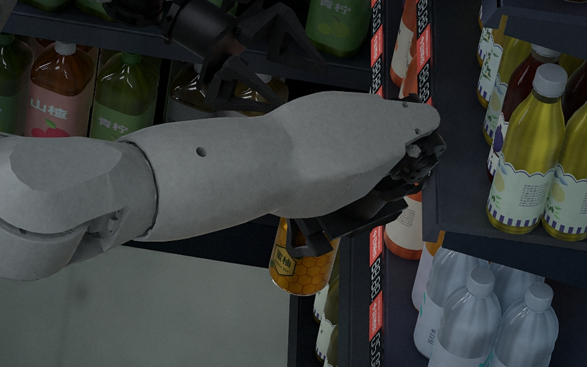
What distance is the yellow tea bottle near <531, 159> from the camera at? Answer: 267 cm
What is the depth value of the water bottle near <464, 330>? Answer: 285 cm
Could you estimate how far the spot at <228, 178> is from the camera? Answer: 228 cm
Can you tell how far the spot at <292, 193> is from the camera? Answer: 235 cm
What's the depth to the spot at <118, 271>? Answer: 410 cm
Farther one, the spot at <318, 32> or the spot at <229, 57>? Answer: The spot at <318, 32>
